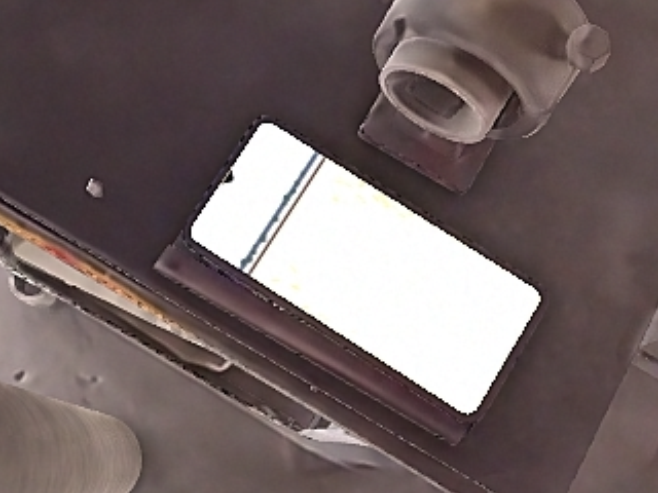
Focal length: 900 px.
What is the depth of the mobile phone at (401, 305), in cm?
41.9
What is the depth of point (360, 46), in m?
0.453
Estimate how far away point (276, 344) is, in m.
0.427
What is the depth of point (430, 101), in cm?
38.8
